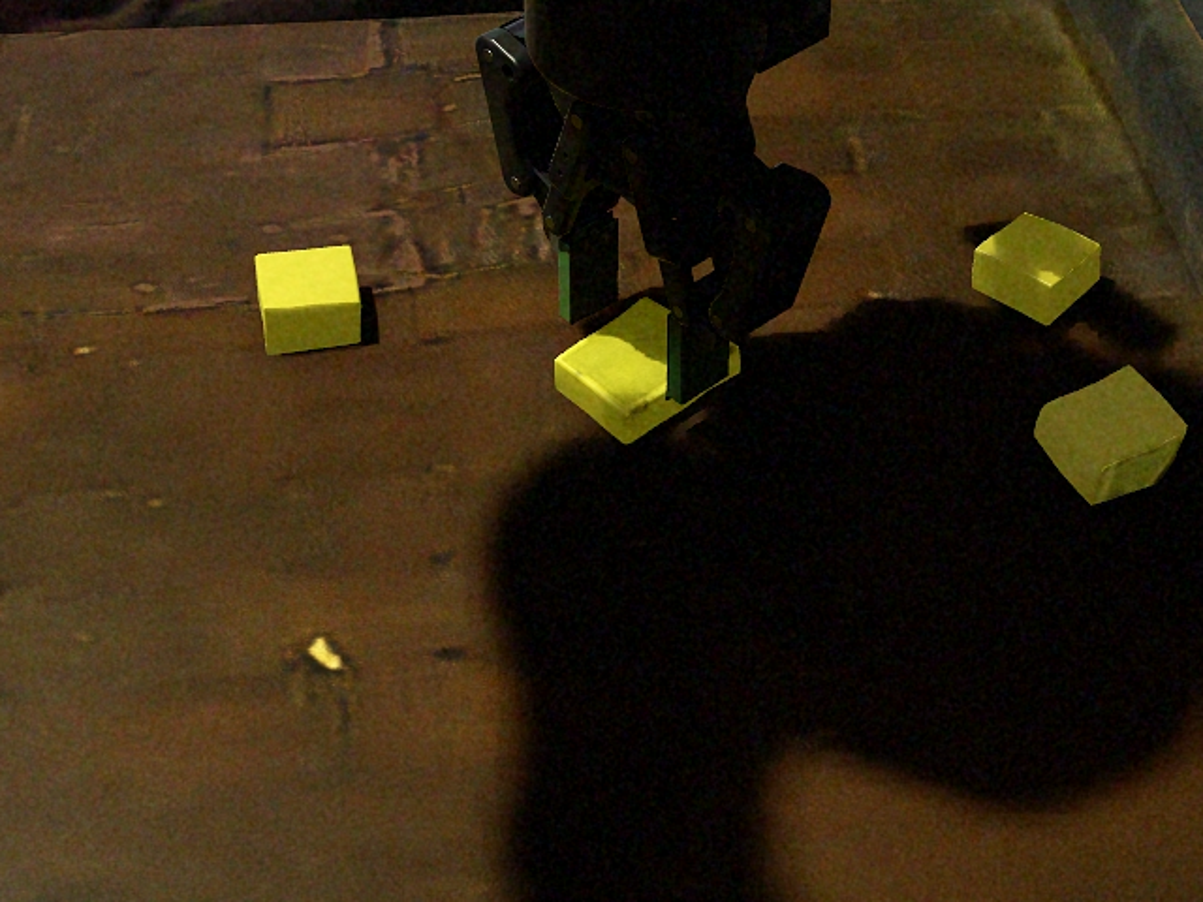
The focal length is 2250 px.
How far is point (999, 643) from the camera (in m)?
0.709
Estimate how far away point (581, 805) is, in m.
0.664
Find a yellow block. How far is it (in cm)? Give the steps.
Pixel: (1023, 264)
Endpoints: (985, 241), (1085, 291)
Span in the image = √((1085 - 985)² + (291 - 241)²) = 112 px
True span ≈ 4.2 cm
Distance = focal length × true span / span in the image = 2250 × 4.2 / 112 = 84.4 cm
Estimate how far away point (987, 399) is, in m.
0.789
